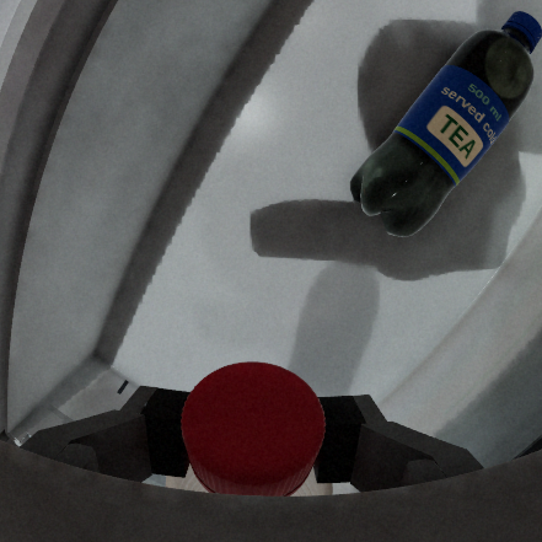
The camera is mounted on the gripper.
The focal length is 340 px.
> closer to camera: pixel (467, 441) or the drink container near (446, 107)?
The drink container near (446, 107)
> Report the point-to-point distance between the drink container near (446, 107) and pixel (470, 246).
Roughly 13.8cm
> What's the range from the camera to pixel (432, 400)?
Roughly 27.9cm
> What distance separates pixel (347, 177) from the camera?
Roughly 26.1cm
